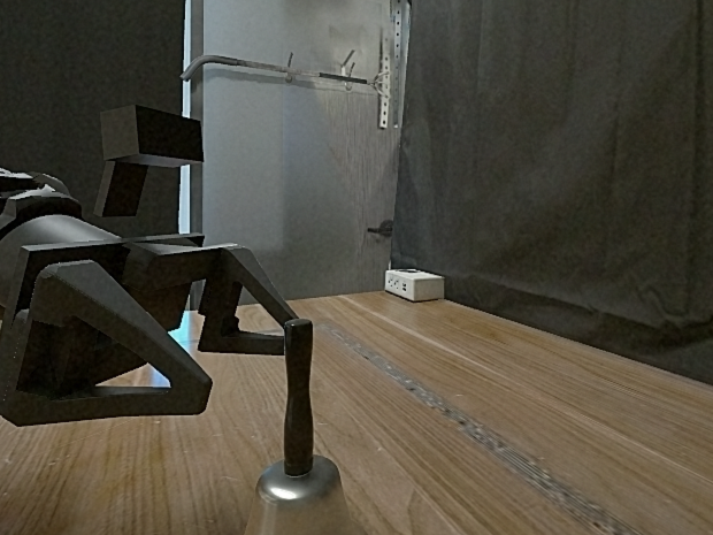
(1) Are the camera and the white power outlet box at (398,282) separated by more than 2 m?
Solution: no
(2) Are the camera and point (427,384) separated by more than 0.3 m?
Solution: yes
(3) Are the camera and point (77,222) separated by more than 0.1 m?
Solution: yes
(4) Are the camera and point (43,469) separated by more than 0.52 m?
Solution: no
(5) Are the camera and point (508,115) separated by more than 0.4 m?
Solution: yes
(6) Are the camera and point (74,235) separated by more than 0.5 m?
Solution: no
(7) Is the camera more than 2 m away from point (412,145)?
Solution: no
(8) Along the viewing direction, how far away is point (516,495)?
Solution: roughly 0.294 m
